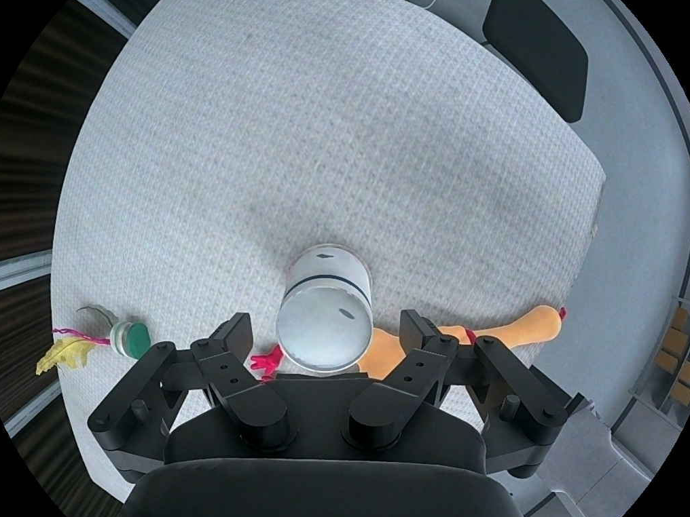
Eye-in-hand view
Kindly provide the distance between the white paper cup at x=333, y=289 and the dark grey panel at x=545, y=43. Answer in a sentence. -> A string stretched from the white paper cup at x=333, y=289 to the dark grey panel at x=545, y=43 would measure 88.1 cm.
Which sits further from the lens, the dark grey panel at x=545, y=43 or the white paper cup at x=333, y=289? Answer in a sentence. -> Of the pair the white paper cup at x=333, y=289 and the dark grey panel at x=545, y=43, the one farther out is the dark grey panel.
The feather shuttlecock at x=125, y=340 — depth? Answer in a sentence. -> The camera's distance to the feather shuttlecock at x=125, y=340 comes out to 18.7 cm.
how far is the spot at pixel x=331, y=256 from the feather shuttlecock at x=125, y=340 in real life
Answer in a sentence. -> The spot at pixel x=331, y=256 lies at a distance from the feather shuttlecock at x=125, y=340 of about 22.5 cm.
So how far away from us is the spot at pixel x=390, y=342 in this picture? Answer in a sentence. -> Judging by eye, the spot at pixel x=390, y=342 is 20.2 cm from the camera.
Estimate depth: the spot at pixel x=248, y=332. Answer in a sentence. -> The depth of the spot at pixel x=248, y=332 is 13.3 cm.
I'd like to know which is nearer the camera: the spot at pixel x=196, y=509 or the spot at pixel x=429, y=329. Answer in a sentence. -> Checking the spot at pixel x=196, y=509 against the spot at pixel x=429, y=329, the one with less depth is the spot at pixel x=196, y=509.
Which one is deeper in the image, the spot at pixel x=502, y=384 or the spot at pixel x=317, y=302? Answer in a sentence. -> Between the spot at pixel x=317, y=302 and the spot at pixel x=502, y=384, the more distant from the lens is the spot at pixel x=317, y=302.
